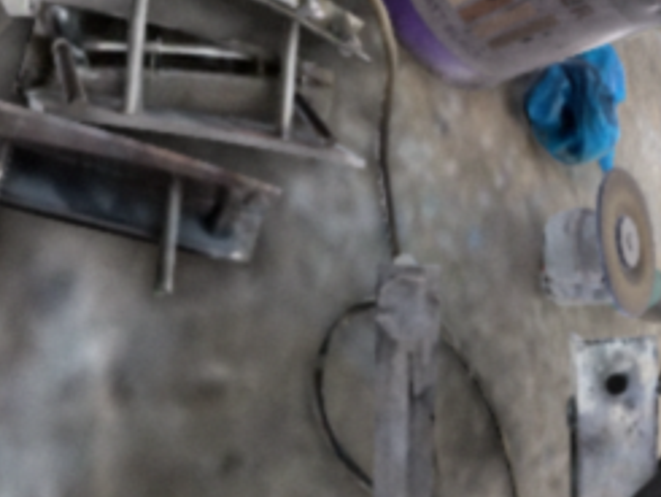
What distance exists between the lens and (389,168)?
34.8 centimetres

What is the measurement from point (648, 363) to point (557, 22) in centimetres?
20.8

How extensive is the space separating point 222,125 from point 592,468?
242 mm

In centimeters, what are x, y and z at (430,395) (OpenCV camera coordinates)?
(2.1, 3.1, 11.7)

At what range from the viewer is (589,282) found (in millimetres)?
371

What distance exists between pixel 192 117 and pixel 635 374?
24.0cm

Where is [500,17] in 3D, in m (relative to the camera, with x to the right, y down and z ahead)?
(0.099, -0.145, 0.325)

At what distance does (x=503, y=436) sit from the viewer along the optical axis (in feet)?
1.252

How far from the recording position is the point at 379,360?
0.386ft

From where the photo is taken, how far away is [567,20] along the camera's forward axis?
1.012 ft

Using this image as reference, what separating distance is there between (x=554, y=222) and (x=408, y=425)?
30.1cm

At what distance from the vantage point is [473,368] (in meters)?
0.371

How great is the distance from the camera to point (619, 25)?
30.4 cm

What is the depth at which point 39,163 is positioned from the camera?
0.748 ft

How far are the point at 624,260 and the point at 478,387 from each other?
5.24 inches

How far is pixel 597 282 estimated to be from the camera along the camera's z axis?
0.377 meters

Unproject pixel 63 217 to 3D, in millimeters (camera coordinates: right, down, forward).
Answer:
(-116, -17, 232)
